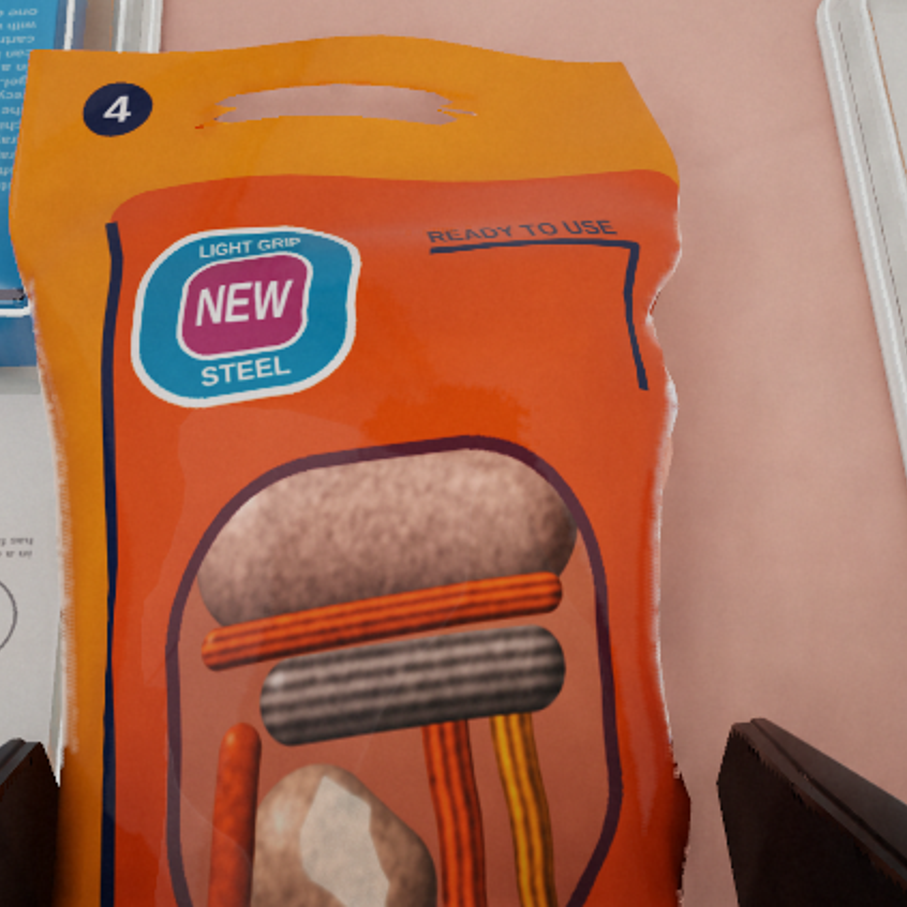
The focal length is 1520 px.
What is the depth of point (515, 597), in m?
0.13
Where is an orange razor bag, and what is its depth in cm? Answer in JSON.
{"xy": [269, 337], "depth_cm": 15.2}
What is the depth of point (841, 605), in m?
0.19
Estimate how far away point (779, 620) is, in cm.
19.3
